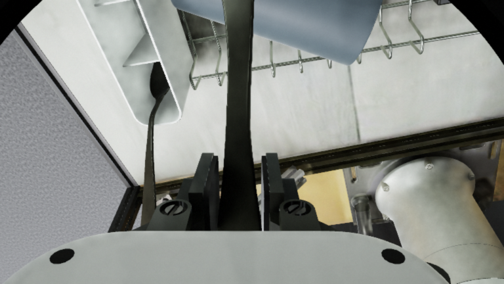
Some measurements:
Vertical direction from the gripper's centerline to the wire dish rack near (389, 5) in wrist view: Up.
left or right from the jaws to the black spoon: Left.
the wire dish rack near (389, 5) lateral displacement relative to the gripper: 13 cm right.
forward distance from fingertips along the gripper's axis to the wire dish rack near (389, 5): 19 cm.
